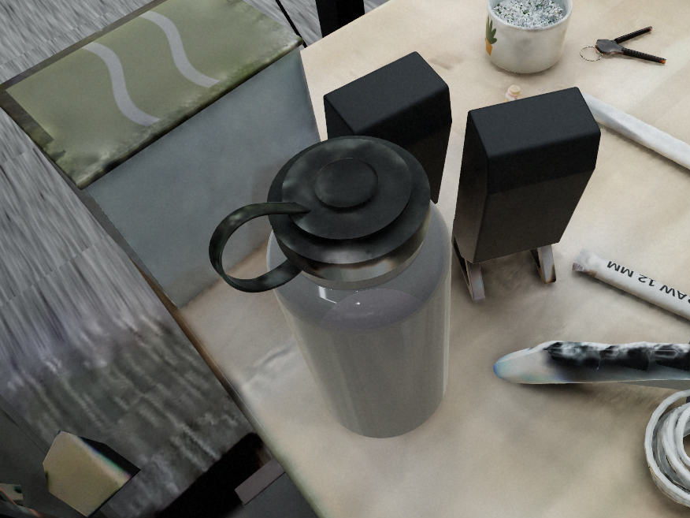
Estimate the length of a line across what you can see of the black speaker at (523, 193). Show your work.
True size ≈ 7.8 cm
Edges: (458, 185), (578, 201)
Apparent size = √((578 − 458)² + (201 − 185)²) = 121 px
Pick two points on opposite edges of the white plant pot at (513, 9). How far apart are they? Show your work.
True size ≈ 7.7 cm
Edges: (486, 22), (567, 28)
Apparent size = √((567 − 486)² + (28 − 22)²) = 81 px
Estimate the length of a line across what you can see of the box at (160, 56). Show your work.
True size ≈ 16.5 cm
Edges: (33, 142), (245, 1)
Apparent size = √((245 − 33)² + (142 − 1)²) = 255 px
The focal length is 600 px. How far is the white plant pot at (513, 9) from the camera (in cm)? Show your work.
Distance from the camera = focal length × true size ÷ apparent size = 600 × 7.7 ÷ 81 = 57.0 cm
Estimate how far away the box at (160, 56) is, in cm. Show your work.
Distance from the camera = focal length × true size ÷ apparent size = 600 × 16.5 ÷ 255 = 38.8 cm
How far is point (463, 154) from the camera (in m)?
0.374
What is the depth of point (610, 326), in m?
0.442
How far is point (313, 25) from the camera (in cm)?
216.1
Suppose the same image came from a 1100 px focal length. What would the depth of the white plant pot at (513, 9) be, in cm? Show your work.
Distance from the camera = focal length × true size ÷ apparent size = 1100 × 7.7 ÷ 81 = 104.6 cm
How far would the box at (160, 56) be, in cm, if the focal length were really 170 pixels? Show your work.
Distance from the camera = focal length × true size ÷ apparent size = 170 × 16.5 ÷ 255 = 11.0 cm
